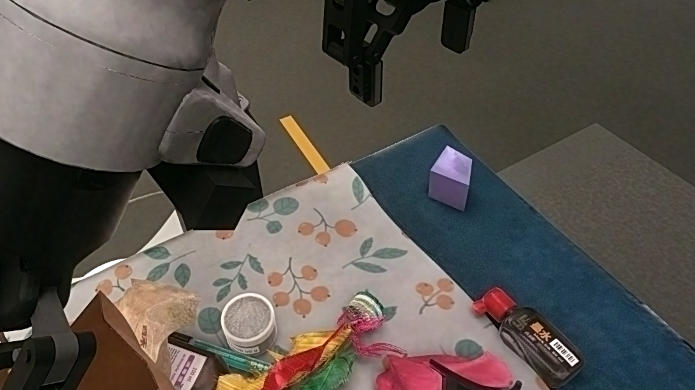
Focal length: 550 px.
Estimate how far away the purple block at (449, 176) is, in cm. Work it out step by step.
Real size ~ 7.2 cm
Edges: (444, 203), (455, 150)
Size in pixels = sqrt((455 - 444)**2 + (203 - 150)**2) = 54 px
Depth = focal length * real size / size in pixels = 550 * 7.2 / 54 = 73.3 cm
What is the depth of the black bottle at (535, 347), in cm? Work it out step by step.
Real size ~ 4.8 cm
Edges: (523, 360), (556, 327)
Size in pixels = sqrt((556 - 523)**2 + (360 - 327)**2) = 47 px
Depth = focal length * real size / size in pixels = 550 * 4.8 / 47 = 56.2 cm
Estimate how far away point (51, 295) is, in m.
0.228
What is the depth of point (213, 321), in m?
0.635
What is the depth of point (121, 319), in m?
0.390
